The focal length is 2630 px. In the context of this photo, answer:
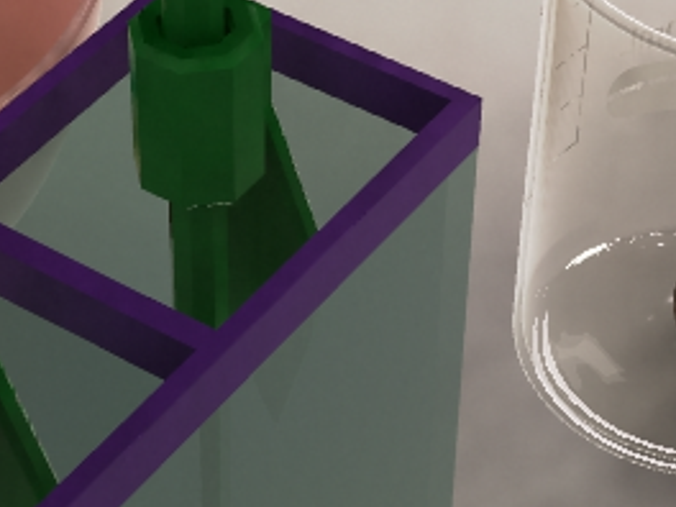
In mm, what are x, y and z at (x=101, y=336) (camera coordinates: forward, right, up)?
(317, -29, -10)

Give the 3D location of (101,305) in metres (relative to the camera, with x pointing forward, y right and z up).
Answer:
(0.313, -0.028, -0.006)

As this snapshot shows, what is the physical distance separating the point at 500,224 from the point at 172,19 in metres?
0.240

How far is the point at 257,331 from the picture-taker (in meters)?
0.312

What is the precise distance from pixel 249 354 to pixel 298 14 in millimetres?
296

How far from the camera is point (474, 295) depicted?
0.534 metres

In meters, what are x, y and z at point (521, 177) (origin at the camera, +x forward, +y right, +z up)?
(0.561, 0.039, 0.016)

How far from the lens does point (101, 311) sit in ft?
1.029

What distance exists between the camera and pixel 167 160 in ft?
1.073

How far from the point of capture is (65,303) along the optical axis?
31.7 centimetres

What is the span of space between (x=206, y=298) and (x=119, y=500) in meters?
0.055

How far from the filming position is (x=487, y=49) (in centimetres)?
59.3

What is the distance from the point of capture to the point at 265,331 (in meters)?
0.314

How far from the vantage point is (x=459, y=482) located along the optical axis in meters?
0.496

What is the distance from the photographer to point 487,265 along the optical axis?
0.540 m
